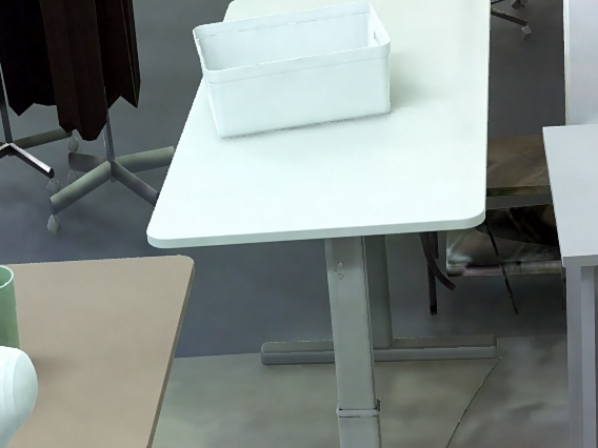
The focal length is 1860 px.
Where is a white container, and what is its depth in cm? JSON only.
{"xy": [310, 79], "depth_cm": 345.8}
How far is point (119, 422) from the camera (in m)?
2.684
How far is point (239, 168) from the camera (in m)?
3.387
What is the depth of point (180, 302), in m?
2.976
